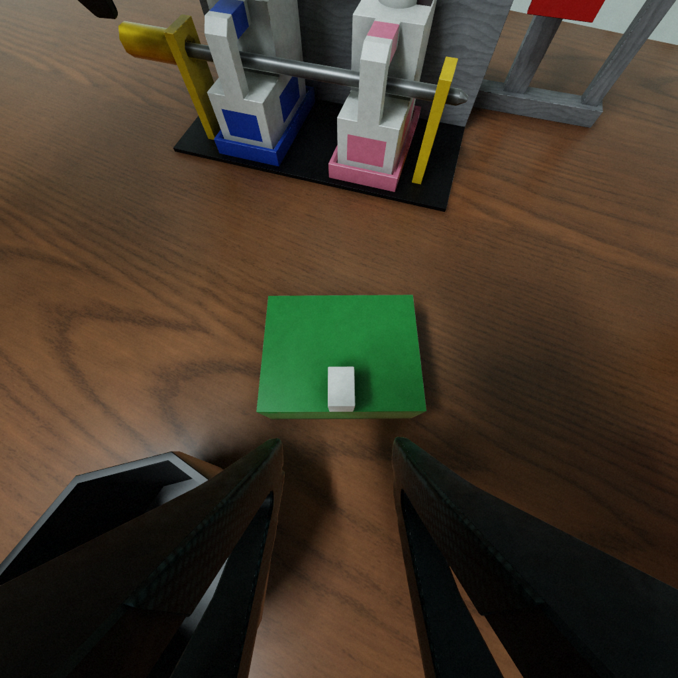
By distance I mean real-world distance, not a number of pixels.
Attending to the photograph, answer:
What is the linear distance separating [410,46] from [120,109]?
28.9 centimetres

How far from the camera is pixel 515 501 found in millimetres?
154

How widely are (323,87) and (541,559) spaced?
361 mm

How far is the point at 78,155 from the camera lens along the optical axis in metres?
0.260

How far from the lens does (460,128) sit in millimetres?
264

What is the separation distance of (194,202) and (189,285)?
0.082 metres

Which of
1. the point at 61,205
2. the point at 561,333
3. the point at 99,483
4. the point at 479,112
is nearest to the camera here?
the point at 99,483

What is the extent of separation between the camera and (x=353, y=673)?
0.129 meters

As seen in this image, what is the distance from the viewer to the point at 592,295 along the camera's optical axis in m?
0.202

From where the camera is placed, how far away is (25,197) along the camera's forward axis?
0.789 feet

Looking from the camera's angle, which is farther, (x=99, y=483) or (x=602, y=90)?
(x=602, y=90)

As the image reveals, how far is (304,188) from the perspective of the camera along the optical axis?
243 millimetres

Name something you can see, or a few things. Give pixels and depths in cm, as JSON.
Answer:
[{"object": "metal rod", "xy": [319, 73], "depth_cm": 19.7}]

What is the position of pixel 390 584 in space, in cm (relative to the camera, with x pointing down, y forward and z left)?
(12.3, 14.1, -2.6)

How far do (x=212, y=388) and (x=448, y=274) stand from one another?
0.599 feet

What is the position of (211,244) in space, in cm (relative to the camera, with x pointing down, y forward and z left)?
(-7.4, 22.1, 10.0)

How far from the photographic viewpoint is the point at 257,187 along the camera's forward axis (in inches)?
9.58

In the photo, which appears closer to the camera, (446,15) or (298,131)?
(446,15)
